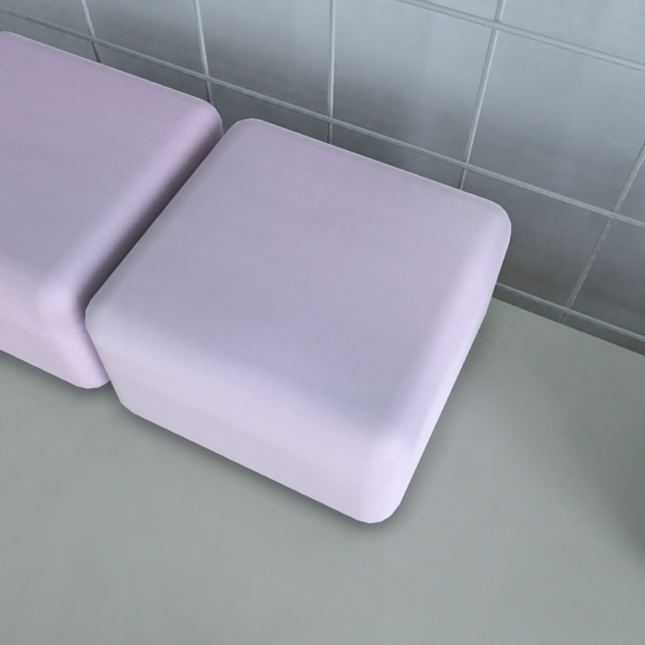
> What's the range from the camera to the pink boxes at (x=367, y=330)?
The pink boxes at (x=367, y=330) has a depth from the camera of 25.6 cm.
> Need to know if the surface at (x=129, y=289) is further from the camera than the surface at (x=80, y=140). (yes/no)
no
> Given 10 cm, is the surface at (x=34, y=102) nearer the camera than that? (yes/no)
no
